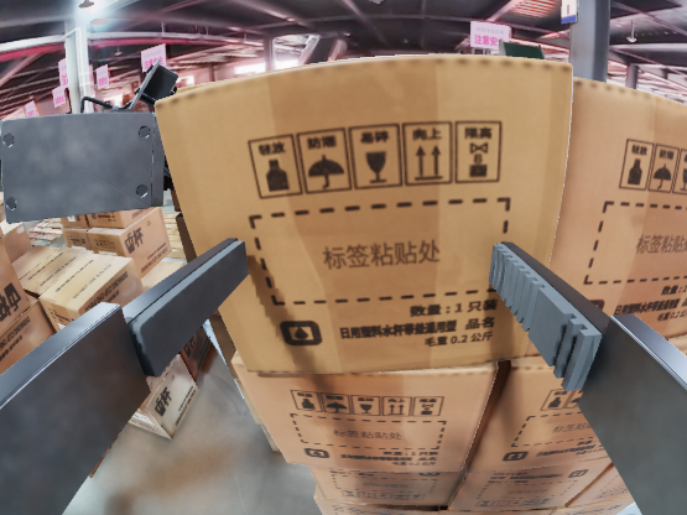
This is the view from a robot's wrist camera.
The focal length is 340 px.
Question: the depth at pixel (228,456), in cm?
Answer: 54.7 centimetres

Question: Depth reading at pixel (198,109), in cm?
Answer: 8.7 centimetres

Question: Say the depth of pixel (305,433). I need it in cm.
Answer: 18.3 centimetres

